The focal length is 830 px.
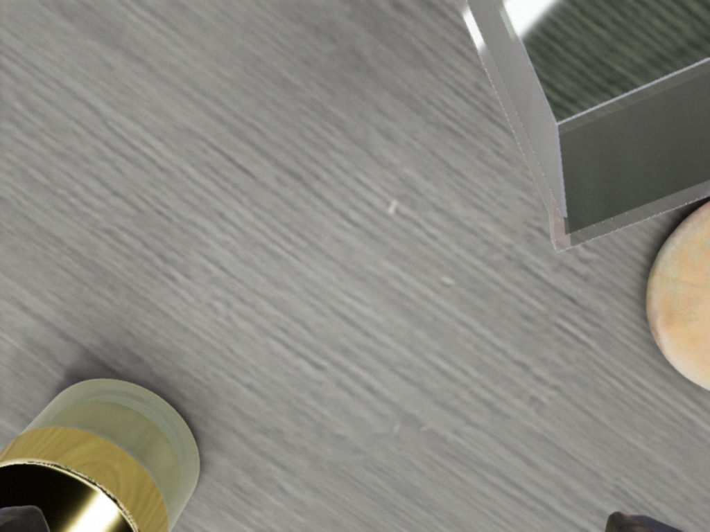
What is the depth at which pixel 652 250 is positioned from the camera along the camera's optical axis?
0.704ft

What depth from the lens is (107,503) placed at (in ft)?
0.726

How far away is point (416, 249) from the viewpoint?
0.226 m

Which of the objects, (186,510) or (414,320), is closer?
(414,320)

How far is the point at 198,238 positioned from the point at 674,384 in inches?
5.45

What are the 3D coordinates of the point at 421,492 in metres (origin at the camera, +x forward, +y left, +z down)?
(0.258, -0.020, 0.070)

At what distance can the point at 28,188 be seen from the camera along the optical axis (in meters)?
0.242

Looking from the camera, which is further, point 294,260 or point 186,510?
point 186,510

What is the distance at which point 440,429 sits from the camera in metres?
0.248

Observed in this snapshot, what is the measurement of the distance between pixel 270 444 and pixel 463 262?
0.087 metres

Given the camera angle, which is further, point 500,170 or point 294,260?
point 294,260

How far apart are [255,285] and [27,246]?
0.233ft

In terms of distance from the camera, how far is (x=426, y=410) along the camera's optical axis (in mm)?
246

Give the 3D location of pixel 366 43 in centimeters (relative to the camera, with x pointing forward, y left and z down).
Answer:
(20.8, -0.3, -5.6)

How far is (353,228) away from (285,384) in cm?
5.6

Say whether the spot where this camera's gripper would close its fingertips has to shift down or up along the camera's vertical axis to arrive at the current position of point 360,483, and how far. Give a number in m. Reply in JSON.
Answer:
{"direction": "down", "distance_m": 0.035}

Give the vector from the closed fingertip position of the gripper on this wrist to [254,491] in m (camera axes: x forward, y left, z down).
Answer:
(0.155, 0.028, 0.040)

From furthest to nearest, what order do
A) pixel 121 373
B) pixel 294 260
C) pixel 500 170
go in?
pixel 121 373, pixel 294 260, pixel 500 170

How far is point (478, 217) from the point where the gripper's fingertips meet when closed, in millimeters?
120

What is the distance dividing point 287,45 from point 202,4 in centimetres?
2.4

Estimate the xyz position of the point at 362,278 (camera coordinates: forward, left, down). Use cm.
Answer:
(23.3, -0.2, 0.3)

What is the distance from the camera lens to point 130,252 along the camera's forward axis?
0.799 feet

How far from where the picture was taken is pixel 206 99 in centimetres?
22.1

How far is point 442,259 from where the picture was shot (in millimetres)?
226

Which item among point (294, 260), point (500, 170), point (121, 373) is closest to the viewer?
point (500, 170)

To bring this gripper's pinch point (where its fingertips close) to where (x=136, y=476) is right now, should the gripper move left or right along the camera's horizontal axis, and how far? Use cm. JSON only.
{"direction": "left", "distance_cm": 5.6}

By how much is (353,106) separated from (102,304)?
3.94 inches
